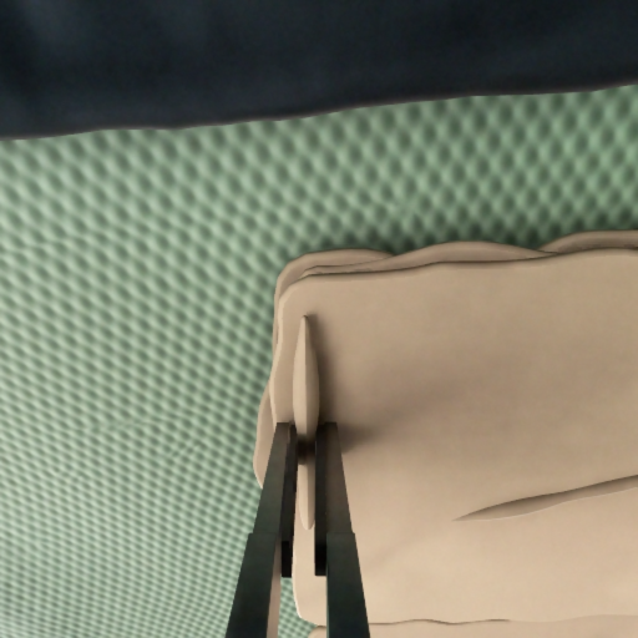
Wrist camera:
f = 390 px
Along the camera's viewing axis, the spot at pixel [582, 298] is eleven centimetres out.
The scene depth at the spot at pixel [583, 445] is fourteen centimetres.
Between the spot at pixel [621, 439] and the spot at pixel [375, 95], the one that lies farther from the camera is the spot at pixel [621, 439].
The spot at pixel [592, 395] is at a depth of thirteen centimetres.
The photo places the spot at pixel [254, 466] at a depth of sixteen centimetres.
